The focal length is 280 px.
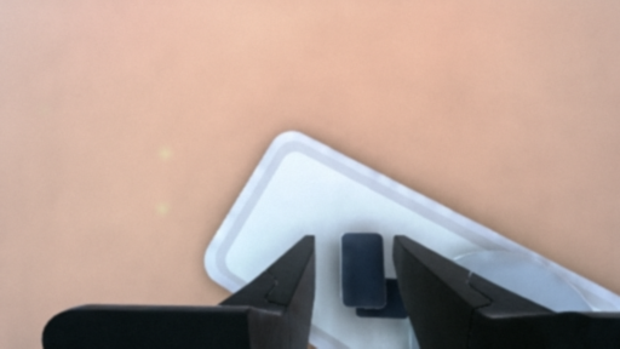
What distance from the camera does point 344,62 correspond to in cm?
16.1

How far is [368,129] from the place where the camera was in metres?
0.151

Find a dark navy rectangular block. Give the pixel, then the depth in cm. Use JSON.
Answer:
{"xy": [356, 289], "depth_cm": 11.1}

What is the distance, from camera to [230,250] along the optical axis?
0.430 feet

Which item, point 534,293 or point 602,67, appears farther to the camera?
point 602,67

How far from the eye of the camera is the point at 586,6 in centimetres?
16.0

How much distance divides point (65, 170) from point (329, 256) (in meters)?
0.156

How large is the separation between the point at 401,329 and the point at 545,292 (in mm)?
57

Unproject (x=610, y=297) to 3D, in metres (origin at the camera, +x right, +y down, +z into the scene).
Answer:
(0.128, 0.052, 0.117)

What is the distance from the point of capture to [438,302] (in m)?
0.069

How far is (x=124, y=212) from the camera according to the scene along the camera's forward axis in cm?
14.9

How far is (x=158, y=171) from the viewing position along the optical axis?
0.502ft

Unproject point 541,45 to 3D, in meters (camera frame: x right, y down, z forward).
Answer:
(0.131, -0.073, 0.156)

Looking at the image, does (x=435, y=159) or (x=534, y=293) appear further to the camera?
(x=435, y=159)

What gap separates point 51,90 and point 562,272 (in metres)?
0.289

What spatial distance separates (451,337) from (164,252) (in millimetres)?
134

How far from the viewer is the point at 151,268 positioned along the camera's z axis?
0.464 ft
